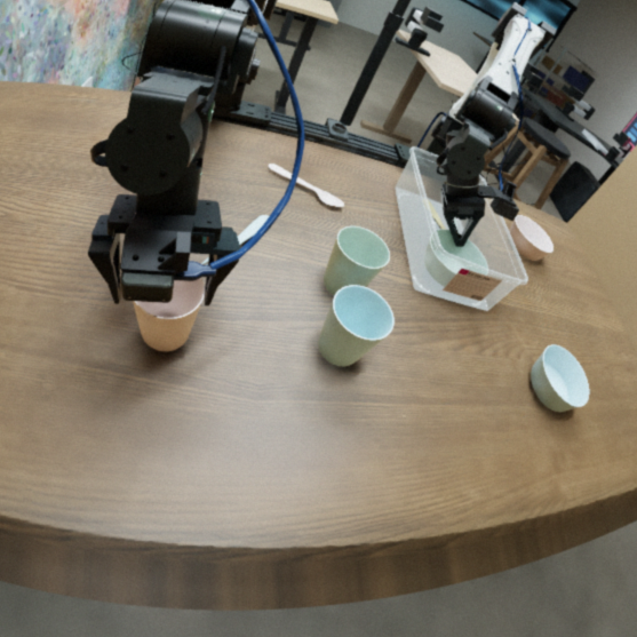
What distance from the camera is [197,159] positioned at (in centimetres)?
32.5

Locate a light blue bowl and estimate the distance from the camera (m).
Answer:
[567, 382], 0.638 m

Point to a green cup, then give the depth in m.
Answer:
[349, 260], 0.509 m

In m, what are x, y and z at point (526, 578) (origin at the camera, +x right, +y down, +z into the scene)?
(0.755, 0.959, 1.168)

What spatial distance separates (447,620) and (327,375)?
3.597 feet

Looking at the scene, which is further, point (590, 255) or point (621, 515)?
point (590, 255)

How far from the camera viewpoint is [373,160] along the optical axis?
0.858 meters

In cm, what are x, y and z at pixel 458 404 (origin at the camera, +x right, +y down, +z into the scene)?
(19.4, 12.0, 54.2)

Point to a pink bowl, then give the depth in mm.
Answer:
[524, 231], 905 mm

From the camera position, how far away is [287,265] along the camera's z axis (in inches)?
22.97

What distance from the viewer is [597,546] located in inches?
52.40

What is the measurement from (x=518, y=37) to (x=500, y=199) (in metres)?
0.294

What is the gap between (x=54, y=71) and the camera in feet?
3.001

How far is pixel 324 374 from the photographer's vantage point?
499 millimetres

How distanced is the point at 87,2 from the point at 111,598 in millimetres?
1546

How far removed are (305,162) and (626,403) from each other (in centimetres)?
83.9

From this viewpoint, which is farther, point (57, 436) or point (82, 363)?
point (82, 363)

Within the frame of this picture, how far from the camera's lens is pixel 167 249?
29.0 centimetres

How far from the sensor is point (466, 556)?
1.351 ft

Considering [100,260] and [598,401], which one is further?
[598,401]
